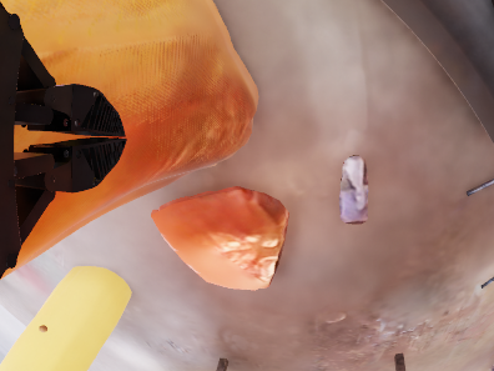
What is the distance that the fingertips are from the spot at (x=150, y=179)? -> 10.7 centimetres
What advance is still needed to bring the fingertips level with the spot at (x=439, y=10)? -> 8.0 centimetres
How far ahead of your fingertips is the spot at (x=467, y=56), counting only the way the gripper faces? -> 10.3 centimetres
